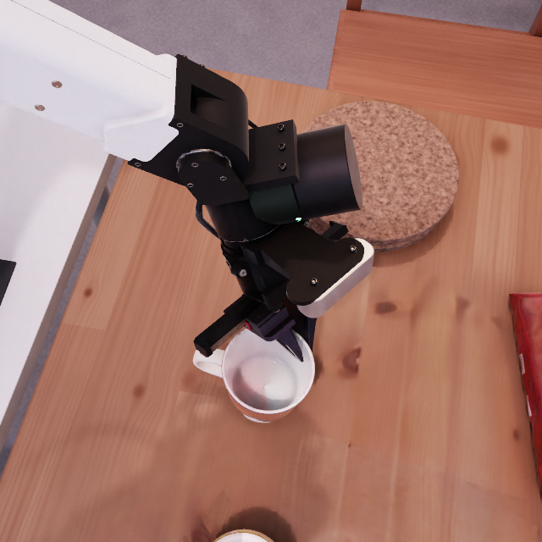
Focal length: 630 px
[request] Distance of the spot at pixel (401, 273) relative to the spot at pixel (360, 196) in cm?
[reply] 24.6 cm
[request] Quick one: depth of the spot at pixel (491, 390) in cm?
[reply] 62.5 cm
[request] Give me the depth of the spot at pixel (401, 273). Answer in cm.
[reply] 67.8 cm
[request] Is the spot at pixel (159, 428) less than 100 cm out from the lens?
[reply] yes
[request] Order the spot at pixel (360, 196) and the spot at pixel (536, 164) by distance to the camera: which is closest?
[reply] the spot at pixel (360, 196)
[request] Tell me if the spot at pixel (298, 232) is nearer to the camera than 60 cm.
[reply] yes
